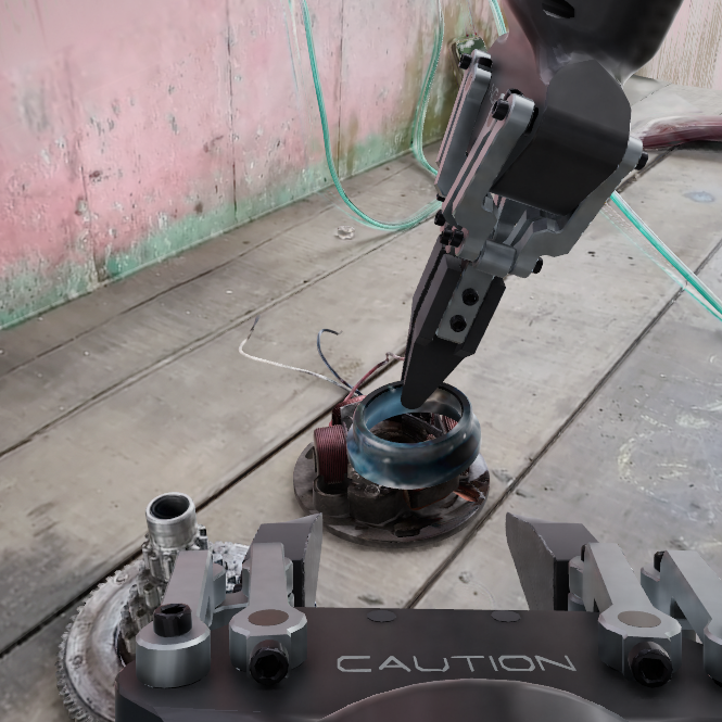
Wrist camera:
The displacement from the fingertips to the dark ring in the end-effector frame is 0 cm left, 1 cm up and 4 cm forward.
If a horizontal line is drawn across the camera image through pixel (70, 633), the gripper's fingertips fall above it.
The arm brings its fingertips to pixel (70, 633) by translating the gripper 15 cm left, 10 cm down and 15 cm forward.
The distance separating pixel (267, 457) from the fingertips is 31 cm.
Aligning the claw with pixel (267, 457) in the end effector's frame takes 8 cm left and 4 cm down.
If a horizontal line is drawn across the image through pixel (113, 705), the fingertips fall above it.
